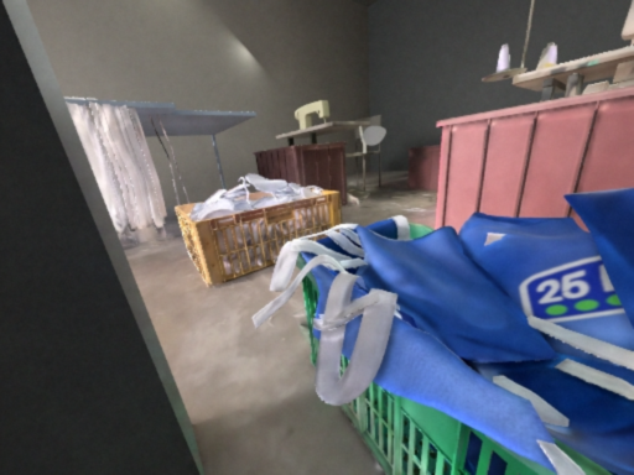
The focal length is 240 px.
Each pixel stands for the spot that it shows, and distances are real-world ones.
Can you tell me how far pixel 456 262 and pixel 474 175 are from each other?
604 millimetres

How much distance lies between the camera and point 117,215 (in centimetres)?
121.2

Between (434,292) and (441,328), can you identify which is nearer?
(441,328)

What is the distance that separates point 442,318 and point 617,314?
0.20m

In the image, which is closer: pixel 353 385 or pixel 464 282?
pixel 353 385

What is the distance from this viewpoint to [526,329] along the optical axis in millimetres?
314

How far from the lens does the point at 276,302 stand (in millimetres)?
427

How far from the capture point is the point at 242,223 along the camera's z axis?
949 millimetres

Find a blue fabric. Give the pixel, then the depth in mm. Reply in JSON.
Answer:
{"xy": [550, 256], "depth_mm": 357}

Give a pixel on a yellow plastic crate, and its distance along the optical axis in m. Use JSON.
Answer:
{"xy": [204, 240], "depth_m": 0.890}

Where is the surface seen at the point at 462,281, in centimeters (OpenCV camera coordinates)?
(25.7, 7.8, 41.6)

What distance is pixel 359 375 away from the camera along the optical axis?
0.24 m

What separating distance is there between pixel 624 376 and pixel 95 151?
169.3 centimetres

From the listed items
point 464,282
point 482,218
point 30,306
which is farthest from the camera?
point 482,218

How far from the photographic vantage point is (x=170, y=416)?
283 millimetres

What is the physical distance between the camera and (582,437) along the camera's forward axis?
195 mm

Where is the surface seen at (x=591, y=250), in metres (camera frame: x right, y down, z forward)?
(0.381, 0.018, 0.328)

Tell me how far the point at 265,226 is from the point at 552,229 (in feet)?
2.90

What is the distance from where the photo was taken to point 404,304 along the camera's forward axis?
1.129ft
